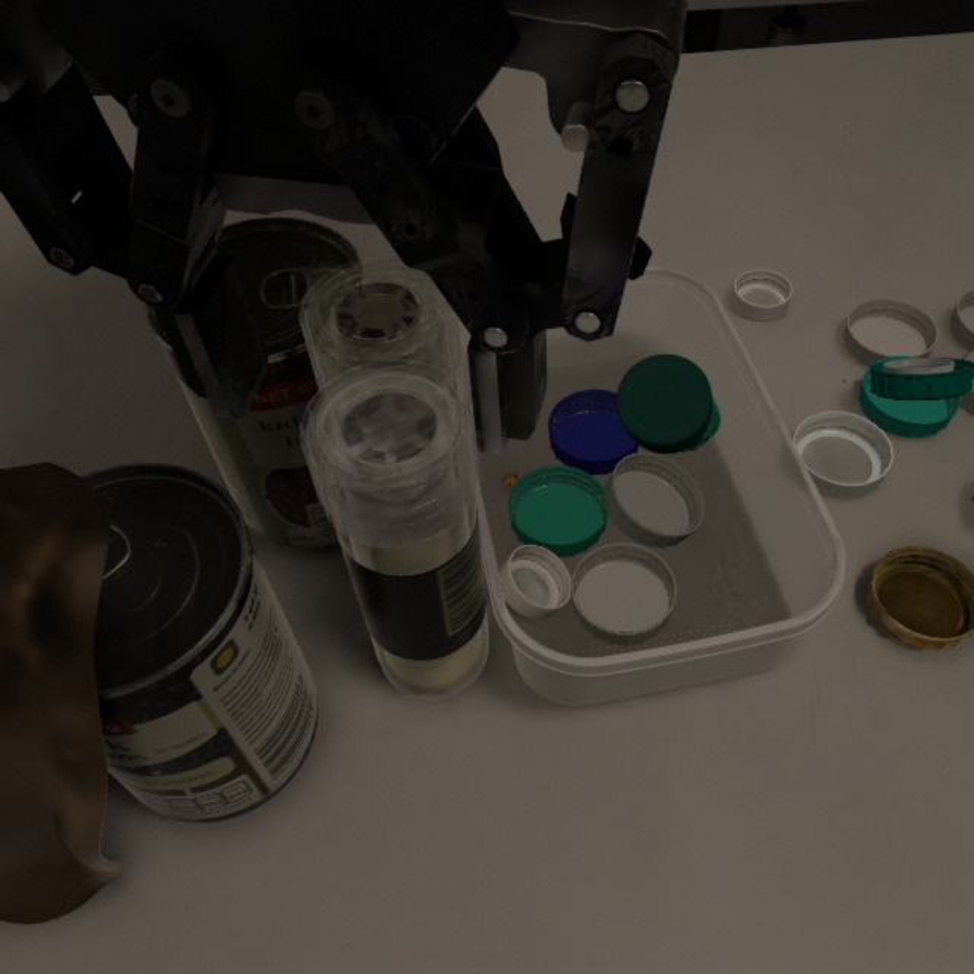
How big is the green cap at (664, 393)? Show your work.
Actual size ≈ 4.1 cm
Edges: (664, 354), (664, 453)
Apparent size = 453 − 354 = 99 px
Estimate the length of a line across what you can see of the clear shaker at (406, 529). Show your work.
Actual size ≈ 4.1 cm
Edges: (337, 538), (477, 520)
Apparent size = √((477 − 337)² + (538 − 520)²) = 141 px
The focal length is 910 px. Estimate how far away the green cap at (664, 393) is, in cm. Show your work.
Depth = focal length × actual size / apparent size = 910 × 4.1 / 99 = 37.7 cm
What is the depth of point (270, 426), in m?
0.316
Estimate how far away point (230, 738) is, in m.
0.271
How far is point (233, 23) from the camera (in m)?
0.146
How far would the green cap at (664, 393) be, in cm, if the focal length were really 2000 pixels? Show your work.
Depth = focal length × actual size / apparent size = 2000 × 4.1 / 99 = 82.8 cm
